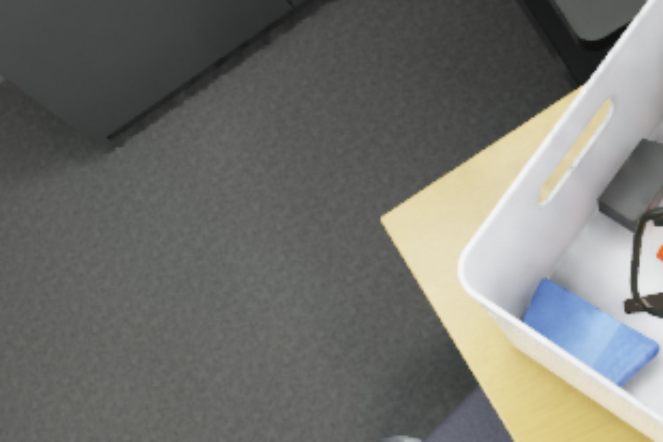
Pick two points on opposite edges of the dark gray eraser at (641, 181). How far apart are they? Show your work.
True span ≈ 4.4 cm
Endpoints: (620, 166), (662, 196)
Span in pixels = sqrt((662 - 620)^2 + (196 - 166)^2) = 52 px
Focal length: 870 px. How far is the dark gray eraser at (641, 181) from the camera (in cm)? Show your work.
Distance = focal length * true span / span in pixels = 870 * 4.4 / 52 = 73.6 cm
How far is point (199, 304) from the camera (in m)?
2.02
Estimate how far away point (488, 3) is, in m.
2.04
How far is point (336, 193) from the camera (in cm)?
200.7
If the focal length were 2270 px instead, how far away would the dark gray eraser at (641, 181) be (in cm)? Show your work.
Distance = focal length * true span / span in pixels = 2270 * 4.4 / 52 = 192.1 cm
